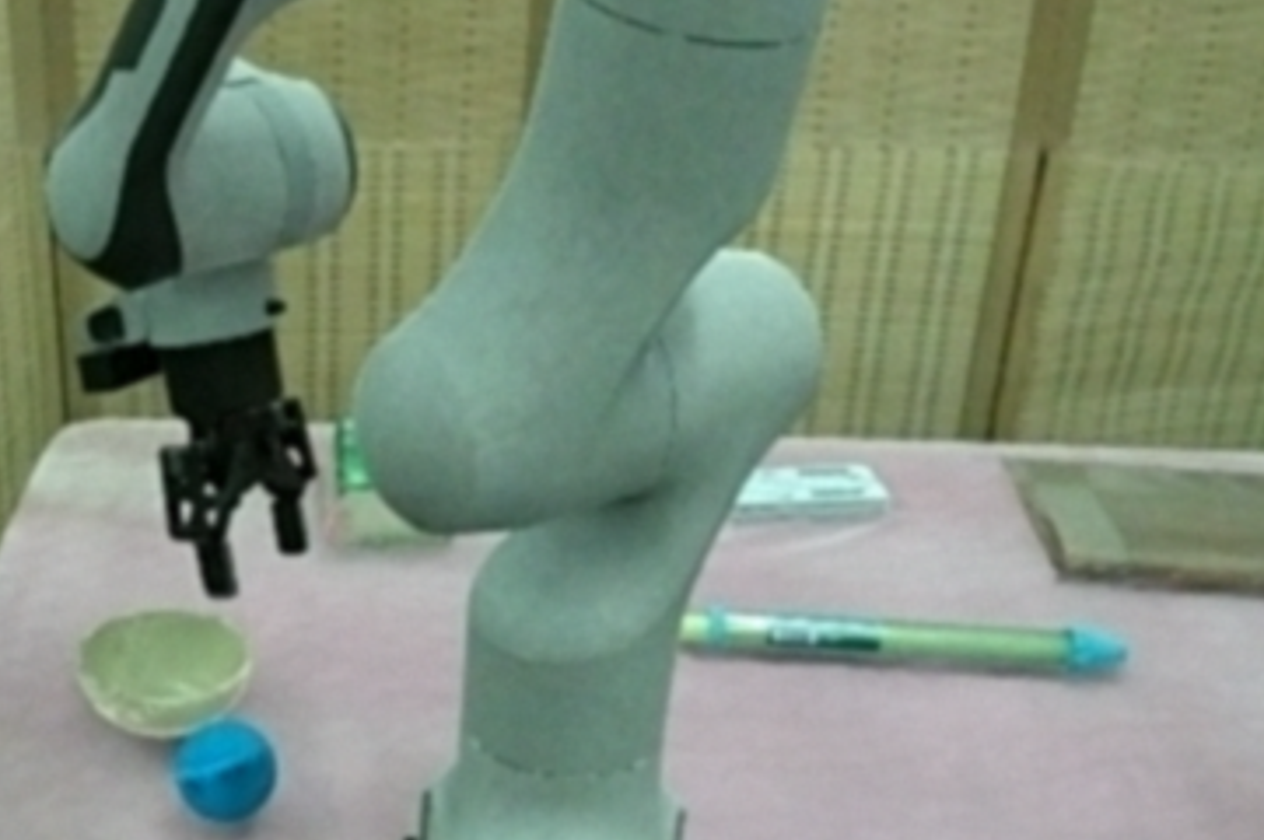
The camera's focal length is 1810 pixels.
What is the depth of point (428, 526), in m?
0.820
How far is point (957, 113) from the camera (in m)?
1.812
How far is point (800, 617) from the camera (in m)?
1.330
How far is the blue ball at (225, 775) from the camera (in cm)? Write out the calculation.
Physical size ≈ 6.3 cm
Opposite edges: (225, 721), (225, 822)
Size in pixels = 822 − 721 = 101 px
Depth = focal length × physical size / size in pixels = 1810 × 6.3 / 101 = 112.9 cm
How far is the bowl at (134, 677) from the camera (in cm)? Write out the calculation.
Physical size ≈ 11.5 cm
Opposite edges: (77, 673), (251, 673)
Size in pixels = 251 − 77 = 174 px
Depth = focal length × physical size / size in pixels = 1810 × 11.5 / 174 = 119.6 cm
